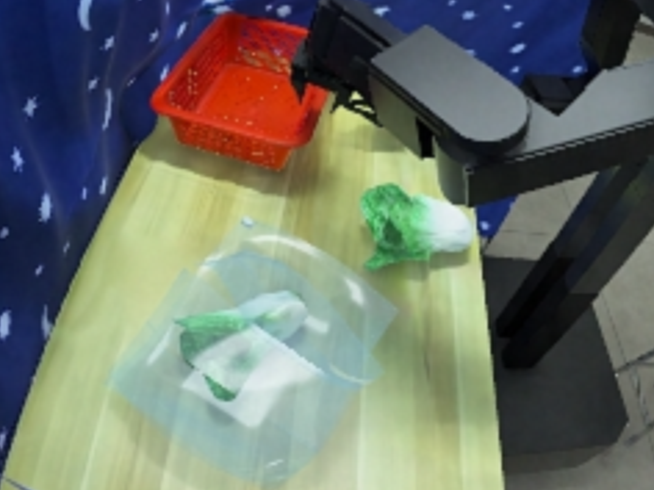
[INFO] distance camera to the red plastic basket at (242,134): 79.5 cm
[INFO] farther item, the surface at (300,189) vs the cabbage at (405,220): the surface at (300,189)
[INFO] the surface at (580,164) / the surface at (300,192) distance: 50.9 cm
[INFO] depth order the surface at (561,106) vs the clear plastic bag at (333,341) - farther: the surface at (561,106)
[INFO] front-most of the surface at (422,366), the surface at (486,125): the surface at (486,125)
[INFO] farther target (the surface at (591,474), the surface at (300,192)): the surface at (591,474)
